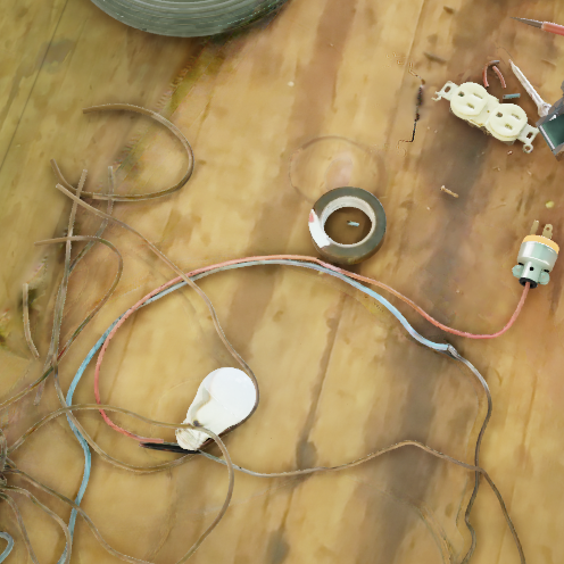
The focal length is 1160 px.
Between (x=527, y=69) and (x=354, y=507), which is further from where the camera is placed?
(x=527, y=69)

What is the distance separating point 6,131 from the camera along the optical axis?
1085 millimetres

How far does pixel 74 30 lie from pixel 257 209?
0.266 m

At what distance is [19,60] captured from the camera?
1.111 m

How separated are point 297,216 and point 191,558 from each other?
309 mm

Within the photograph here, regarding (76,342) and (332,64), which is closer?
(76,342)

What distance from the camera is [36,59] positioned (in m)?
1.110

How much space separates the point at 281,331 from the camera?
0.994 m

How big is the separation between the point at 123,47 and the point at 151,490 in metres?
0.426

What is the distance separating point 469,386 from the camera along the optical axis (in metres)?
0.964

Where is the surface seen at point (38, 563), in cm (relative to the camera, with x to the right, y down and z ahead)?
(-19.3, 22.2, 92.2)

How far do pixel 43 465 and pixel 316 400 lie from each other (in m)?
0.234

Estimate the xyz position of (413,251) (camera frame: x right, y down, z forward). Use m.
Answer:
(0.115, -0.026, 1.010)

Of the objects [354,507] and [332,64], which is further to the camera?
[332,64]

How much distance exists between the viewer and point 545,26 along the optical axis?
3.489 feet

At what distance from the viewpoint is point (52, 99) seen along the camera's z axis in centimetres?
109.3

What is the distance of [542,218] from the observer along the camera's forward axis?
1.011 metres
